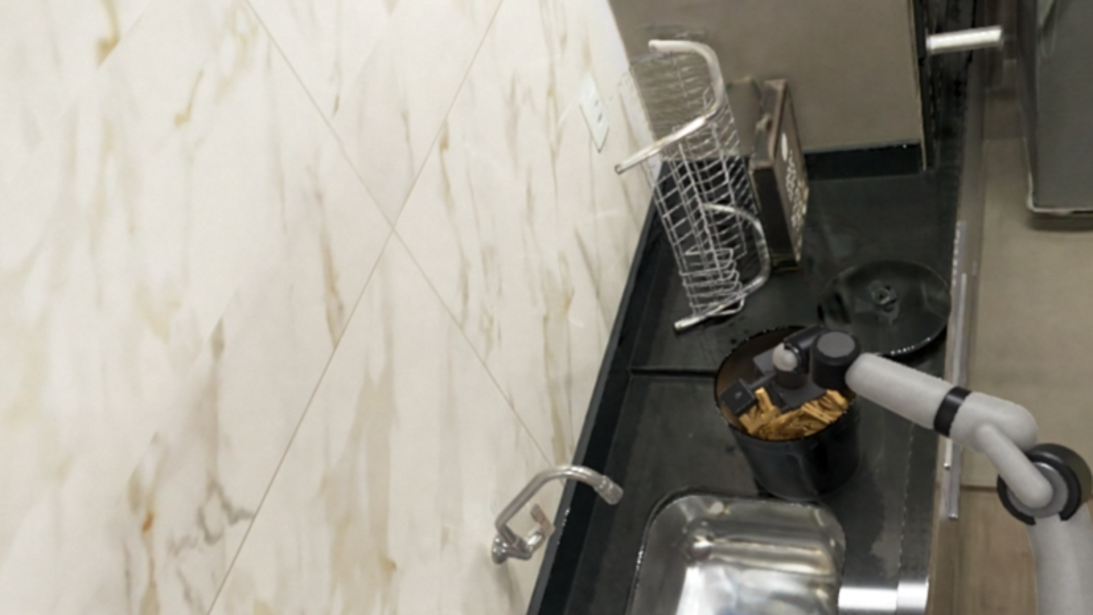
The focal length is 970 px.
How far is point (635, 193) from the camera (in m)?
1.951
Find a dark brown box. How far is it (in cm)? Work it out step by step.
Location: (771, 138)
Edge pixels: (762, 94), (796, 272)
Size in pixels = sqrt((796 - 762)^2 + (272 - 94)^2) = 181 px
Real size ≈ 34.1 cm
Distance from the camera = focal length * real size / size in pixels = 970 * 34.1 / 181 = 182.7 cm
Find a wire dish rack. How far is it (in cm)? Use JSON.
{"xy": [657, 147], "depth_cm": 158.7}
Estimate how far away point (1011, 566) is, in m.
2.265
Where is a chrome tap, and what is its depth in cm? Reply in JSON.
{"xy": [504, 538], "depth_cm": 141.9}
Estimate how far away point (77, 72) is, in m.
0.808
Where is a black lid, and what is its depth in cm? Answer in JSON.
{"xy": [872, 300], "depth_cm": 175.0}
